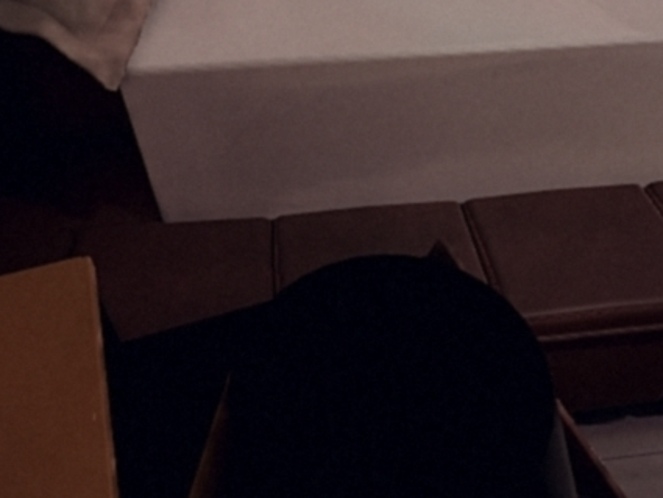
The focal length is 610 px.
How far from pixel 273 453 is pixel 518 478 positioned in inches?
0.65

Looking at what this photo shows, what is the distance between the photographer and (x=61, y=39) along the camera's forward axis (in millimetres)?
552

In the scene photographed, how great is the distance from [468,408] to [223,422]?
18 mm

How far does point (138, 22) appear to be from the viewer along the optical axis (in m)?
0.623

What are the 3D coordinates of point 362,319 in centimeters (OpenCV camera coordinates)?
(0.3, 0.6, 4.9)

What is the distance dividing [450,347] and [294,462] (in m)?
0.014

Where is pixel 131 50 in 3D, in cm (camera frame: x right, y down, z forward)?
(-18.7, -18.6, 59.4)

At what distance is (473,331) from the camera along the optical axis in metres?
0.047

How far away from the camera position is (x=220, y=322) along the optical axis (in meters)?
0.467

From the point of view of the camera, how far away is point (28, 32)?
549 millimetres

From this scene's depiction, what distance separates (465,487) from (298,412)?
0.013m

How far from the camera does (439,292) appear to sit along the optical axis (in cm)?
5.0

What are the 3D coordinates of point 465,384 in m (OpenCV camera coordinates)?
(0.010, 0.010, 0.044)

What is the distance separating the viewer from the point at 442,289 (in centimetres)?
5.0

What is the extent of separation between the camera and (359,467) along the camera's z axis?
41 millimetres

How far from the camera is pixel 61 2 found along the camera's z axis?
570 millimetres
